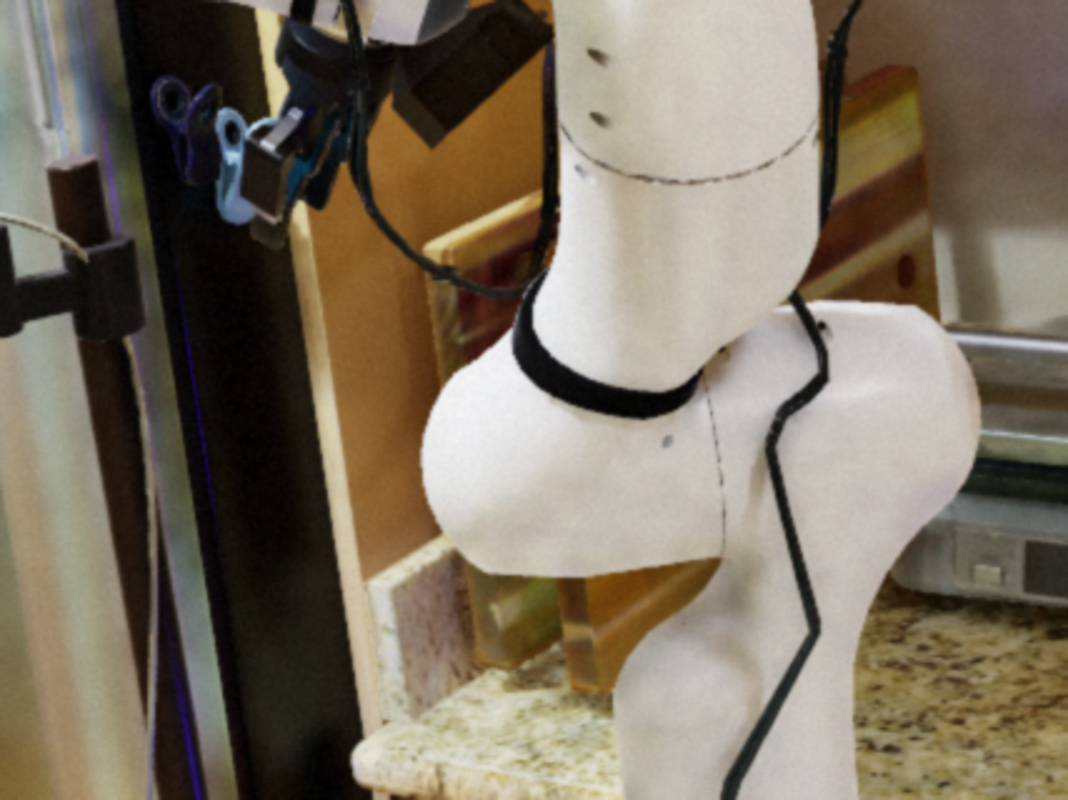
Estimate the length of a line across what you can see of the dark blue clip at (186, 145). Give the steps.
True span: about 6.1 cm
Edge pixels: (186, 85), (186, 182)
Span in pixels = 182 - 85 = 97 px
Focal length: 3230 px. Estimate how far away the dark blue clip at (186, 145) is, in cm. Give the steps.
Distance from the camera = focal length * true span / span in pixels = 3230 * 6.1 / 97 = 203.1 cm
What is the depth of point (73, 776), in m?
2.128
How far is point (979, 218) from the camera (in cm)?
249.6
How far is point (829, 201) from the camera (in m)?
1.459
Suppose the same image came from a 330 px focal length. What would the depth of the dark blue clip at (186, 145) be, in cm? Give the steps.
Distance from the camera = focal length * true span / span in pixels = 330 * 6.1 / 97 = 20.8 cm
